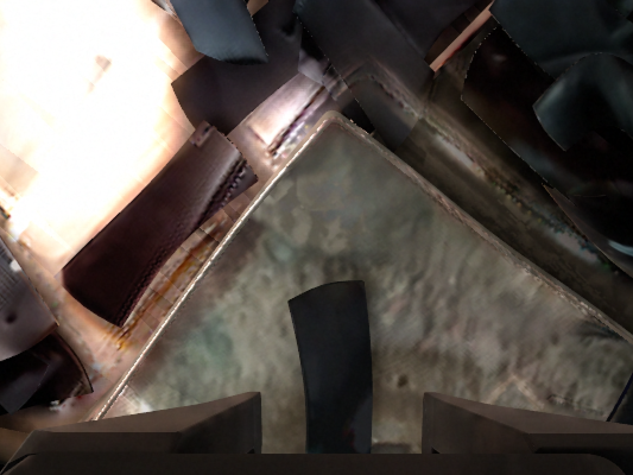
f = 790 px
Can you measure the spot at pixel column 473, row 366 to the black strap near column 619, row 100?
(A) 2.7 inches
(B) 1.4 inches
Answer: (A)
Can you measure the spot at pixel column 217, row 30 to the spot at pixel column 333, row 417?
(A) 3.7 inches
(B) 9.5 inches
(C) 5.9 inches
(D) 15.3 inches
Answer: (A)
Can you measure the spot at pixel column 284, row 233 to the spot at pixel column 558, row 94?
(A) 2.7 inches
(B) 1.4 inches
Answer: (A)
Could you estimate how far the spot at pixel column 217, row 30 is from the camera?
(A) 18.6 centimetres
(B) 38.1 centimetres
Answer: (A)
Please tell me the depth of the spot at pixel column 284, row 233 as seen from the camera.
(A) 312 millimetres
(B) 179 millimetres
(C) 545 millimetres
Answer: (B)
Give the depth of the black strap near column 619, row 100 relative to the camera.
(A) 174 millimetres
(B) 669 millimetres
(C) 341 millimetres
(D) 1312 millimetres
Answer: (A)
